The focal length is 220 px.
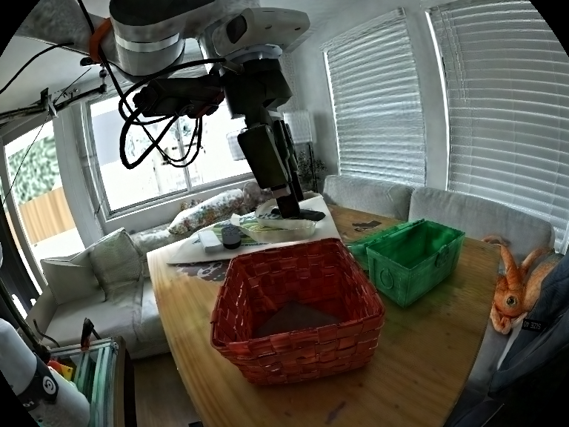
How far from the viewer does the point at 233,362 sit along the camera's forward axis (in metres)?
0.138

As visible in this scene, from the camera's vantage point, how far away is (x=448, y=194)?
98.8 centimetres

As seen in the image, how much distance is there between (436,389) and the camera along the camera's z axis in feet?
0.398

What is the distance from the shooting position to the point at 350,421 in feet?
0.392

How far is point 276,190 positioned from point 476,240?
0.397 meters

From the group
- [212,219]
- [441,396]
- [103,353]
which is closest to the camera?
[441,396]

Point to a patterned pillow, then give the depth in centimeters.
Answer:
(202,210), 168.7 centimeters

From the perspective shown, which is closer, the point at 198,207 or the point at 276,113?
the point at 276,113

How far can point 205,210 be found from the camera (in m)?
1.691

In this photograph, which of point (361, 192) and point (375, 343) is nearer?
point (375, 343)

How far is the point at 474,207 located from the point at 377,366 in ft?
3.646

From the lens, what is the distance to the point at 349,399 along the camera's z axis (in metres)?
0.141

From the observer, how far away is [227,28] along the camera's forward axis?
149 millimetres

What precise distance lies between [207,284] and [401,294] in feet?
0.945

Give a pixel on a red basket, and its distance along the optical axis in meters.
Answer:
[264,285], 0.259 meters

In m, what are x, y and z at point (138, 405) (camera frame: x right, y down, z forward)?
(-0.834, 1.097, 0.744)

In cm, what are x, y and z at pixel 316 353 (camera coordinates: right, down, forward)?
(2.4, 10.4, 14.2)

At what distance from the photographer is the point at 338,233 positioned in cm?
45.2

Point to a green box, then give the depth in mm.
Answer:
[416,252], 312 mm

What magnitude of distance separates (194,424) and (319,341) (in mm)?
1126
